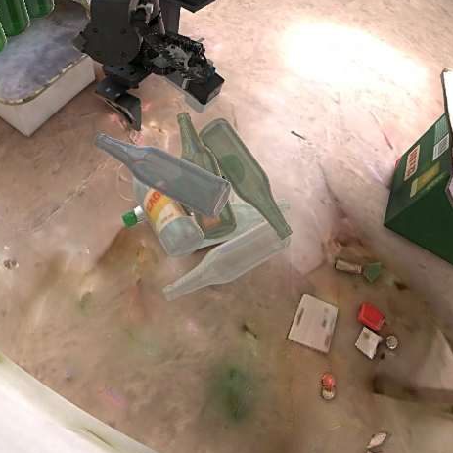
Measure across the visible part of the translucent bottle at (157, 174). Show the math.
Real size: about 6.8 cm
Edges: (151, 188), (169, 152)
Size in the image = sqrt((169 - 151)^2 + (188 - 152)^2) = 40 px
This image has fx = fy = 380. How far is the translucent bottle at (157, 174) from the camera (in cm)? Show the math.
Distance from the camera = focal length * real size / size in the image = 380 * 6.8 / 40 = 64.6 cm
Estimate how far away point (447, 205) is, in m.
0.717
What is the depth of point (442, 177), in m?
0.671
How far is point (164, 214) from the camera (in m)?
0.651
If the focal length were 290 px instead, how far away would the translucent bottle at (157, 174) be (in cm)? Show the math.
Distance from the camera = focal length * real size / size in the image = 290 * 6.8 / 40 = 49.3 cm
